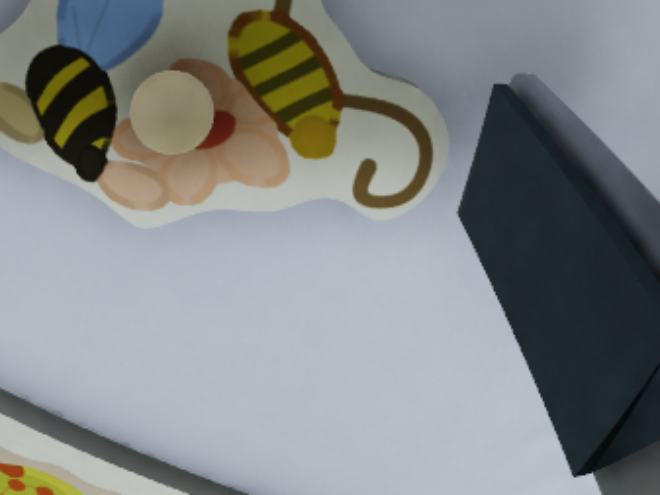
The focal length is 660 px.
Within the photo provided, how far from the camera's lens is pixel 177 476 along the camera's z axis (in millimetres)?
145

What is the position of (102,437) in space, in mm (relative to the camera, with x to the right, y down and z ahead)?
(-49, 44, 138)

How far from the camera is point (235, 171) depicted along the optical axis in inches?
4.20

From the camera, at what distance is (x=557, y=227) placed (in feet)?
0.215

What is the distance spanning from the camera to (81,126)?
97 millimetres

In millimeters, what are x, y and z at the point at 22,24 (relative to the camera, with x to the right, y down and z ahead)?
(-46, -33, 87)

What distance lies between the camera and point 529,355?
0.232 feet

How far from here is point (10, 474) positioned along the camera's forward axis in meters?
0.137

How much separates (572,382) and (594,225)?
0.015 meters

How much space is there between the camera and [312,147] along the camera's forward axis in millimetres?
107

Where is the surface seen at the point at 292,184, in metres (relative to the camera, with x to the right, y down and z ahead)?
(-0.006, -0.011, 0.110)

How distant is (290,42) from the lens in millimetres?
97

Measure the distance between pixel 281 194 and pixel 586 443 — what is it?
0.068m

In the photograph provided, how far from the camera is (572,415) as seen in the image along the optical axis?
6.1 centimetres

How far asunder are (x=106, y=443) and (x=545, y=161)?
113mm
